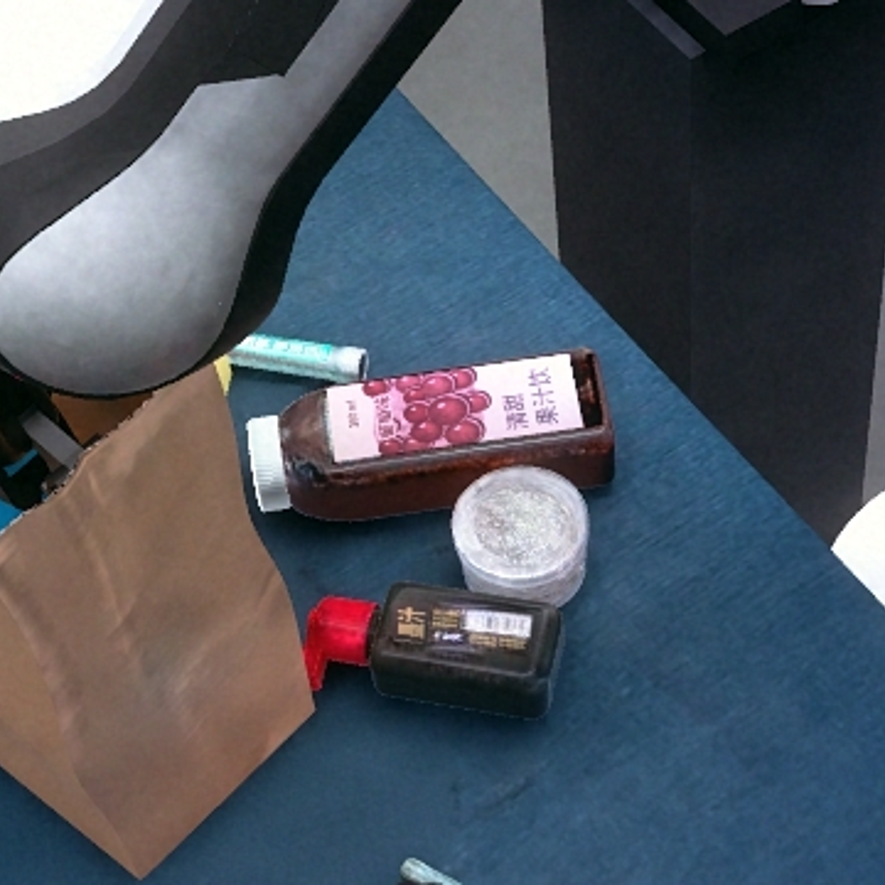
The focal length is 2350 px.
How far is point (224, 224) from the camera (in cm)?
60.2
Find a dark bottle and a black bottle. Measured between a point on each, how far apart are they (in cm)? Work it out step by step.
Dark bottle: pixel (401, 465), depth ≈ 101.6 cm
Black bottle: pixel (470, 633), depth ≈ 96.6 cm
Difference across the image ≈ 7.2 cm
Depth difference = 101.6 − 96.6 = 5.0 cm
Total distance = √(difference across the image² + depth difference²) = √(7.2² + 5.0²) = 8.8 cm
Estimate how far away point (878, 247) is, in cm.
139.4
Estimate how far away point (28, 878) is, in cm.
97.2
